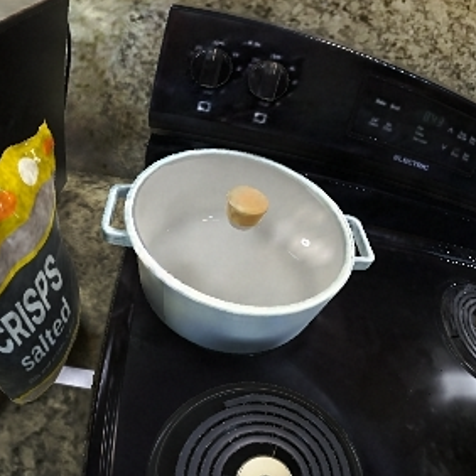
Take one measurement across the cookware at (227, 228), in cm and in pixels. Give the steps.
Physical size ≈ 24.0 cm
Opposite edges: (128, 191), (347, 273)
Apparent size = √((347 − 128)² + (273 − 191)²) = 234 px
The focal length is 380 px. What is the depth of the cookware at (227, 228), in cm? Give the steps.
Depth = focal length × physical size ÷ apparent size = 380 × 24.0 ÷ 234 = 39.0 cm
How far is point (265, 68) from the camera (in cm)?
41.3
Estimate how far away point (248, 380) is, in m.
0.414
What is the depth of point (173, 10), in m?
0.370
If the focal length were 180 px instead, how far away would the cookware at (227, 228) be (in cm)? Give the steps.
Depth = focal length × physical size ÷ apparent size = 180 × 24.0 ÷ 234 = 18.5 cm
